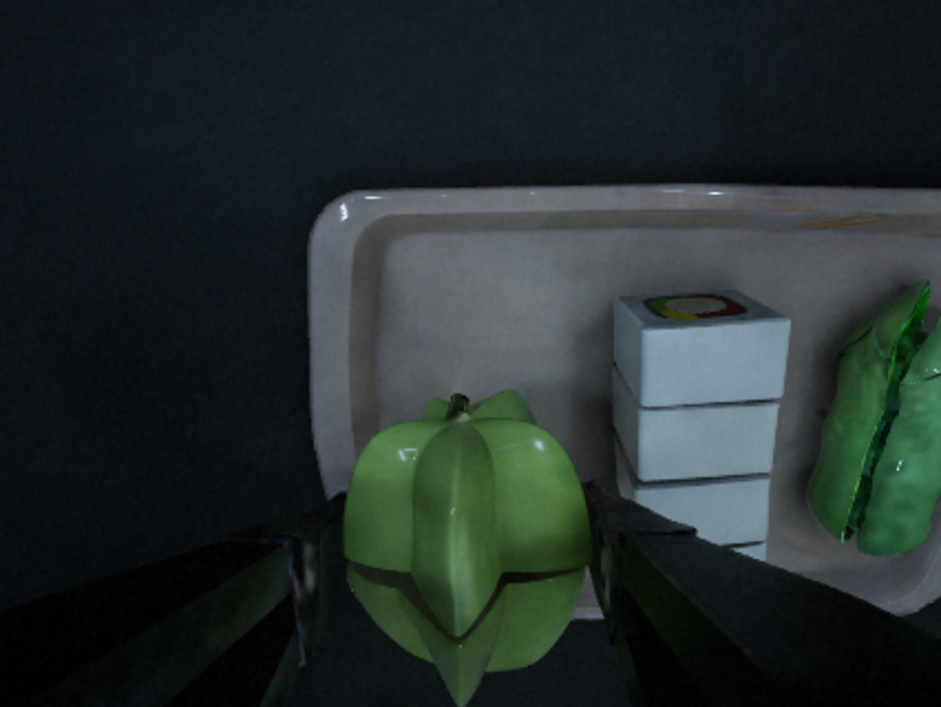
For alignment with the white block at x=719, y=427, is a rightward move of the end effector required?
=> Yes
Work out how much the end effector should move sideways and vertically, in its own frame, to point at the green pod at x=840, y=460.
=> Right: 109 mm and down: 15 mm
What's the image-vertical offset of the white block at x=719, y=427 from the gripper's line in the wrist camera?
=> Up: 6 mm
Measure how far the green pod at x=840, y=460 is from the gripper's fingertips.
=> 119 mm
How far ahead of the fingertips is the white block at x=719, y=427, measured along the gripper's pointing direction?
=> 25 mm
